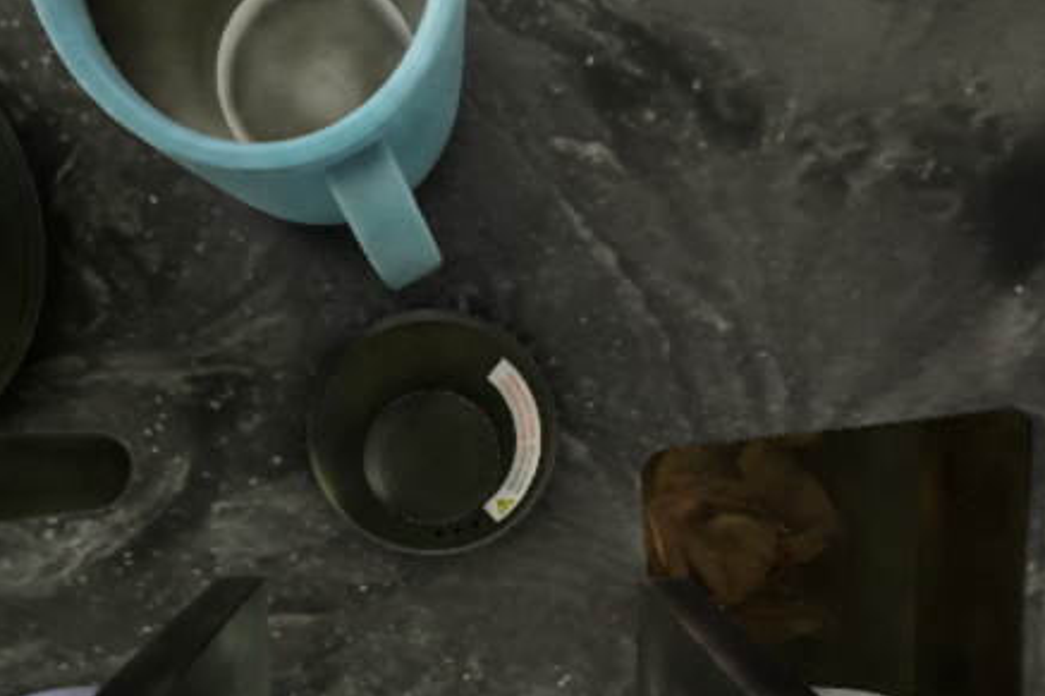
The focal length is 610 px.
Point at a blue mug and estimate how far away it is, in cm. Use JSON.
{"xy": [324, 44], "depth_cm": 18.9}
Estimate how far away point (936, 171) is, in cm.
20.0
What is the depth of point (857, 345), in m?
0.209
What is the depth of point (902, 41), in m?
0.194
